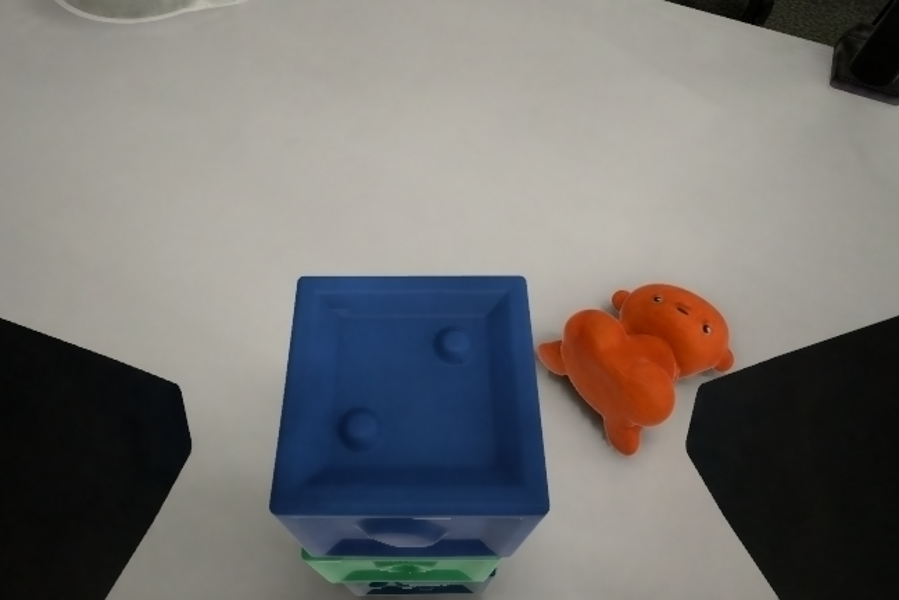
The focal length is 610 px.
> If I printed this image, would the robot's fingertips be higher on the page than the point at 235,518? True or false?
True.
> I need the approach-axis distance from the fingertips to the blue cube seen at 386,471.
About 2.1 cm along the axis.
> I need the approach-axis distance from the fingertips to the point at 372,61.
About 38.2 cm along the axis.
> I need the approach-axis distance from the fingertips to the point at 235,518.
About 12.7 cm along the axis.
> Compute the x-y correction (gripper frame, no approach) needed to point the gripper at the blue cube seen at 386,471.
Move 1.0 cm to the left and 2.9 cm down.
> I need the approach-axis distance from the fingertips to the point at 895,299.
About 22.3 cm along the axis.
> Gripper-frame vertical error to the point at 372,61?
For the arm to point straight at the point at 372,61, its up/down shift in the gripper's frame is 2.2 cm up.
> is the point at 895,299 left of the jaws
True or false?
false
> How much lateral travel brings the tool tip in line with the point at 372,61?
About 4.1 cm to the left.
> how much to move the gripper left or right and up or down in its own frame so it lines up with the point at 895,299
In the gripper frame, pointing the fingers straight at the point at 895,299 calls for a shift of 25.0 cm to the right and 8.6 cm down.
